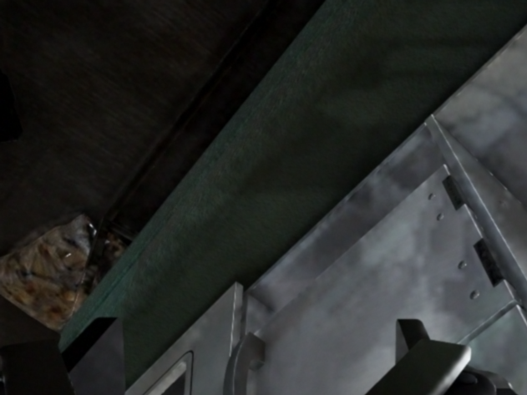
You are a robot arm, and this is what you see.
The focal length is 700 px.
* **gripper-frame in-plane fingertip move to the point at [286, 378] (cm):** left 0.9 and down 14.1
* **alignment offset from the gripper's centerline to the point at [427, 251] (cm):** right 8.6 and down 4.3
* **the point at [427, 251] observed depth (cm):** 47.0
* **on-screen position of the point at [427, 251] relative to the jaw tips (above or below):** above
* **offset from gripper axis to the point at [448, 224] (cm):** right 10.1 and down 2.5
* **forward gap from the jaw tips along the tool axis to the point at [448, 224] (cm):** 29.1
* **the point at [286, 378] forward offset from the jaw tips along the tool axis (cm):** 30.2
